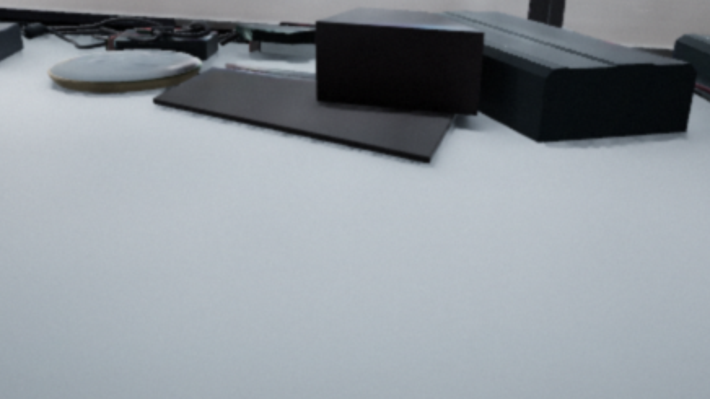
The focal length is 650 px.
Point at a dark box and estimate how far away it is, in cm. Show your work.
Pixel: (424, 48)
Edge pixels: (316, 51), (481, 66)
Apparent size = √((481 - 316)² + (66 - 51)²) = 166 px
Actual size ≈ 13.0 cm
Distance = focal length · actual size / apparent size = 650 · 13.0 / 166 = 50.9 cm
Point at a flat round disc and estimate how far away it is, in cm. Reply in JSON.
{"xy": [77, 72], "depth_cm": 57.0}
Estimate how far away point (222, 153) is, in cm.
43.2
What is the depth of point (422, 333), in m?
0.253
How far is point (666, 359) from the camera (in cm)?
24.1
